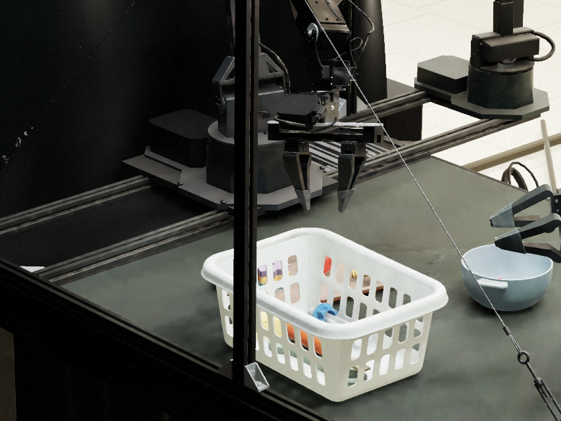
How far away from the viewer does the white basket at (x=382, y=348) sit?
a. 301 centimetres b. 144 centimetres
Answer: a.
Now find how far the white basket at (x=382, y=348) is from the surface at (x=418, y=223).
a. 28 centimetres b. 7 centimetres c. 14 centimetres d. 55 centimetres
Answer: d.
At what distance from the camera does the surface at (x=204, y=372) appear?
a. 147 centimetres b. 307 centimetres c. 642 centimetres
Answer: b.
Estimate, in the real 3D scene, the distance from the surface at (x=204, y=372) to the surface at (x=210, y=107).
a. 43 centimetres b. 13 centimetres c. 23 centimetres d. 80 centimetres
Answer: d.
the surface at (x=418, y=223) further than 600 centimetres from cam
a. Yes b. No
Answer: b.
